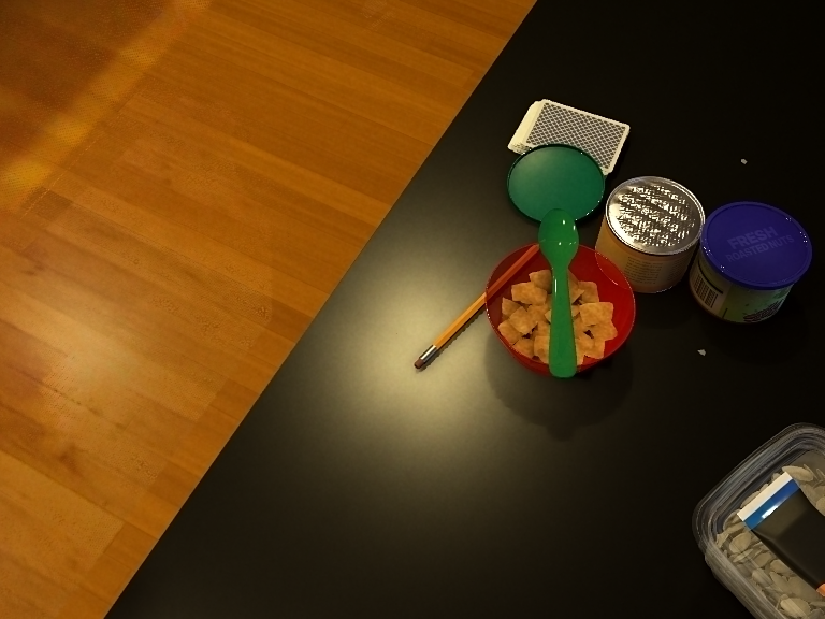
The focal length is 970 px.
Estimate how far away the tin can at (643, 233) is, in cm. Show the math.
Real size ≈ 8.0 cm
Edges: (602, 219), (693, 250)
Size in pixels = sqrt((693 - 602)^2 + (250 - 219)^2) = 96 px
Depth = focal length * real size / size in pixels = 970 * 8.0 / 96 = 80.8 cm
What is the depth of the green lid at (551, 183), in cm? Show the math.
Real size ≈ 9.1 cm
Edges: (507, 183), (604, 183)
Size in pixels = 604 - 507 = 97 px
Depth = focal length * real size / size in pixels = 970 * 9.1 / 97 = 91.0 cm
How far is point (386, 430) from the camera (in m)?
0.78
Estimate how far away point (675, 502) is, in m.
0.75
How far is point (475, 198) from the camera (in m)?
0.91
